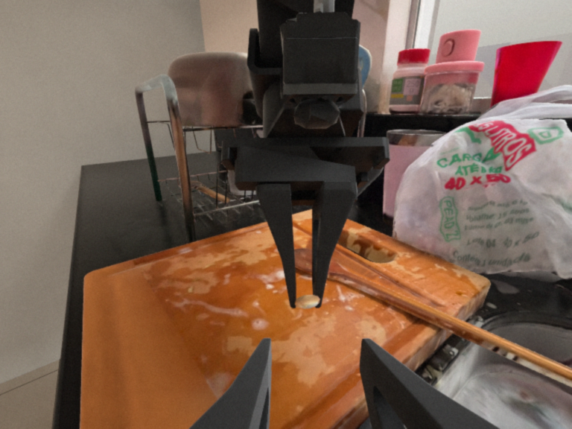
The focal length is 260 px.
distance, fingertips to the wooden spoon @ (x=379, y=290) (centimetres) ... 18.7
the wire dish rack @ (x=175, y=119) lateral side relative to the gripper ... left
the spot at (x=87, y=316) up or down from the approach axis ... down
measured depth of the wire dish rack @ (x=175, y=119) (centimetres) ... 34.9
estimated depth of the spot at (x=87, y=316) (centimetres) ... 24.7
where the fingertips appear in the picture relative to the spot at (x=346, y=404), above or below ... above
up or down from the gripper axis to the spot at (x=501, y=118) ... up
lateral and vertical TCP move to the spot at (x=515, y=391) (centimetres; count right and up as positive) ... 26.3, -21.0
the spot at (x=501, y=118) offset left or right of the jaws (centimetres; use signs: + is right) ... 27.9
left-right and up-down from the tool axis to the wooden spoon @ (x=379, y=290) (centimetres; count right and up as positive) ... 8.4, -6.9
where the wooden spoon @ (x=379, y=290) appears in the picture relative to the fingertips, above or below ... above
